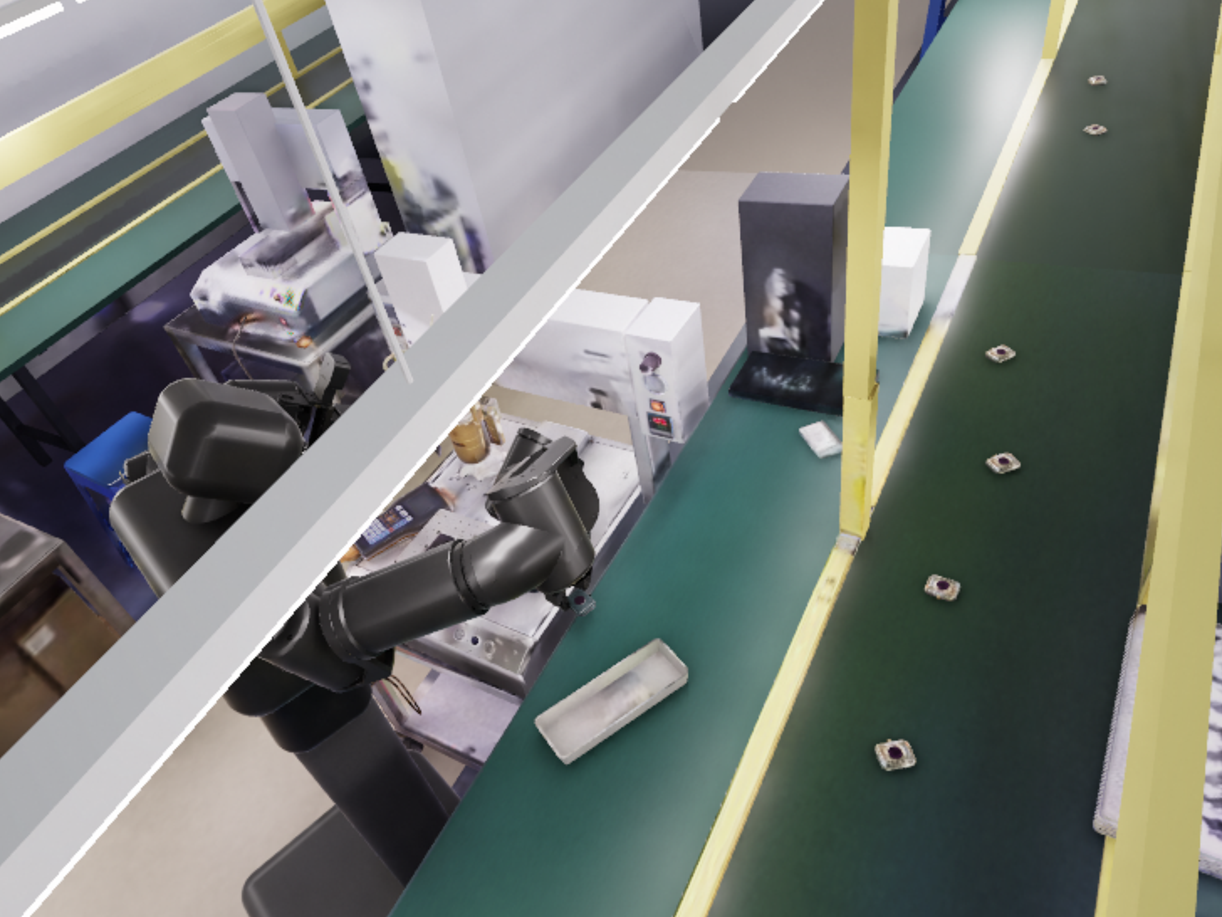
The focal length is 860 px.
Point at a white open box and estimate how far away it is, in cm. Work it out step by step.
Position in the image: (588, 702)
Edges: (549, 743), (677, 657)
Span in pixels = √((677 - 549)² + (743 - 657)²) = 154 px
Real span ≈ 23.3 cm
Depth = focal length · real span / span in pixels = 860 · 23.3 / 154 = 130.1 cm
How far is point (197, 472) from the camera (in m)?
0.969
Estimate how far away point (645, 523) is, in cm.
154.8
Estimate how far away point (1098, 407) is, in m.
1.524
